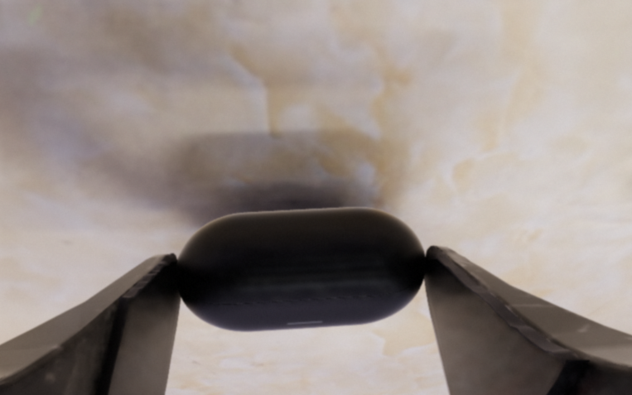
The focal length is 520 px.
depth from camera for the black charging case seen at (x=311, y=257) ~128 mm
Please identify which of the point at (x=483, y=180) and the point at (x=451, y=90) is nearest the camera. The point at (x=451, y=90)
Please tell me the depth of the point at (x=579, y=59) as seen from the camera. ~124 mm
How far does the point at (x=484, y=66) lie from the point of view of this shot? ~124 mm
